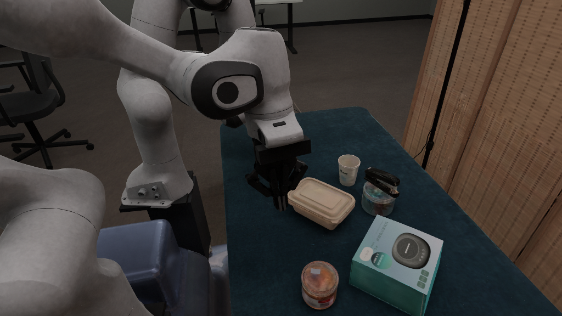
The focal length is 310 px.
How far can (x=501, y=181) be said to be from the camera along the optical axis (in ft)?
4.658

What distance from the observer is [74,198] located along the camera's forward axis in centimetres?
46.1

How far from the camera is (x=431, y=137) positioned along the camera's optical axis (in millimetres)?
1465

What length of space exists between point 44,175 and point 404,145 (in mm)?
2069

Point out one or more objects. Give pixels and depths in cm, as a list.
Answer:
- clear round tub (381, 209): 89.9 cm
- black stapler (385, 177): 88.0 cm
- beige food container (299, 209): 92.1 cm

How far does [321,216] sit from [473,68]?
1213mm

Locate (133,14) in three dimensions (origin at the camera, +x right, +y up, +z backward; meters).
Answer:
(-0.351, 0.344, -0.753)

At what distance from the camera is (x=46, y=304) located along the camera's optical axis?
0.363m

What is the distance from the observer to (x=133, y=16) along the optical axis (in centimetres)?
75.4

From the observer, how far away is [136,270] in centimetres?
77.0

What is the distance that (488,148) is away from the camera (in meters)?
1.473

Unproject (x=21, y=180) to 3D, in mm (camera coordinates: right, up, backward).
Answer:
(-333, -29, -409)

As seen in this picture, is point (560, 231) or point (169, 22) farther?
point (560, 231)

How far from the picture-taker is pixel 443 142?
1773 millimetres

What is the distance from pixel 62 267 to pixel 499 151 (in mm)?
1656

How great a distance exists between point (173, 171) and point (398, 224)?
0.667 meters

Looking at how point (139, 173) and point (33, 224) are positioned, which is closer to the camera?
point (33, 224)

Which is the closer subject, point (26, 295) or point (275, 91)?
point (26, 295)
